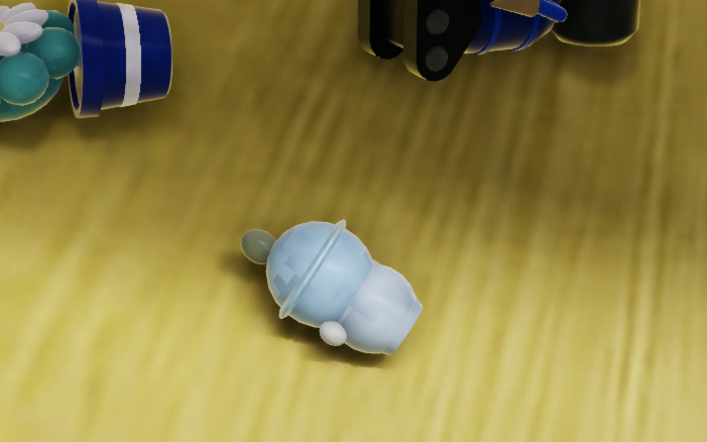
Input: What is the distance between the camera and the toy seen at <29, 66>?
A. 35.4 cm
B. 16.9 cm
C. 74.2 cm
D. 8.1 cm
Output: A
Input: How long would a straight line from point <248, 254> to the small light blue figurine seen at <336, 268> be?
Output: 2.0 cm
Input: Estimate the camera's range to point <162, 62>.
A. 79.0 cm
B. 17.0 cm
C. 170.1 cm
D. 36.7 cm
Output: D
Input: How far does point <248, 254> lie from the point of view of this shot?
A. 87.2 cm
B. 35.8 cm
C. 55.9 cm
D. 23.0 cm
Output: B
